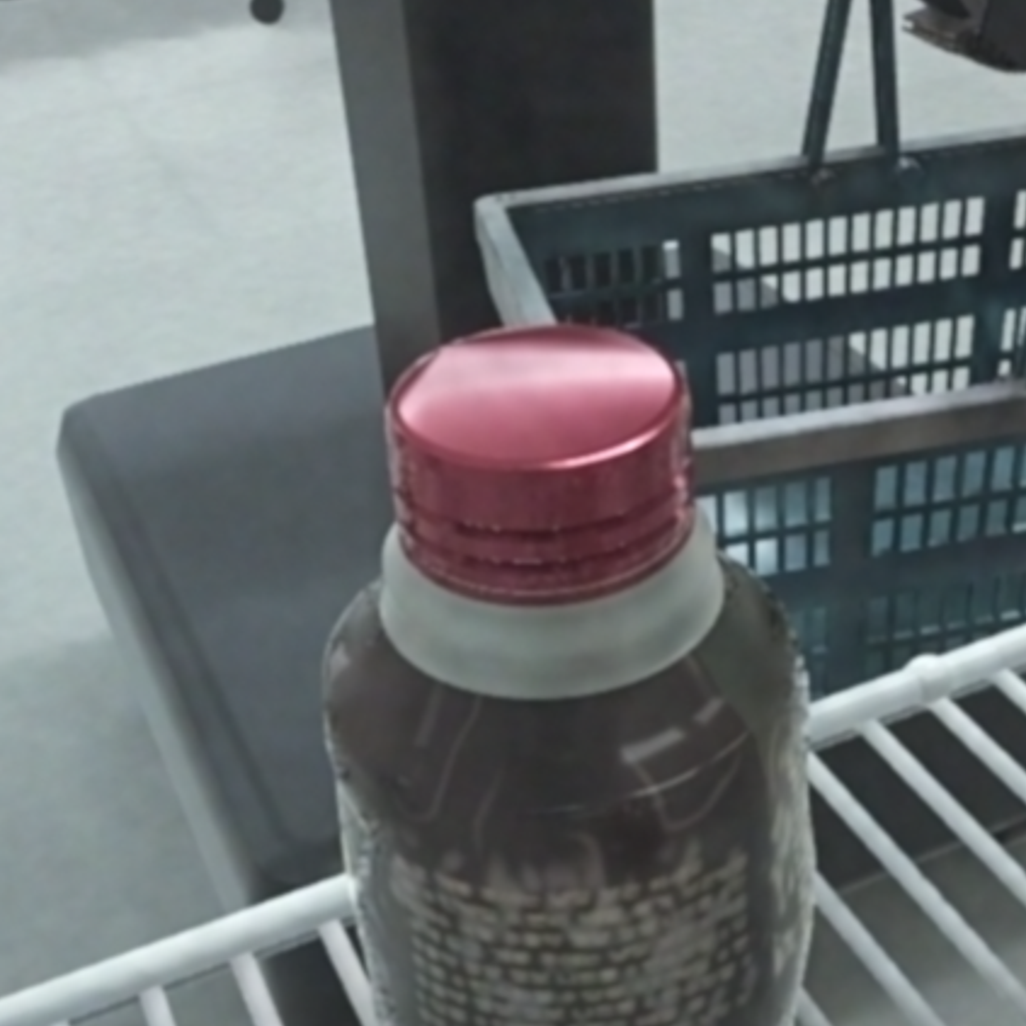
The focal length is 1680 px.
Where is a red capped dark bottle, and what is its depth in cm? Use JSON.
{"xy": [505, 811], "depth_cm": 20.0}
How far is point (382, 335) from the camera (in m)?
1.125
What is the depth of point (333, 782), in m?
0.887
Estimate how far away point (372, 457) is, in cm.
115.2
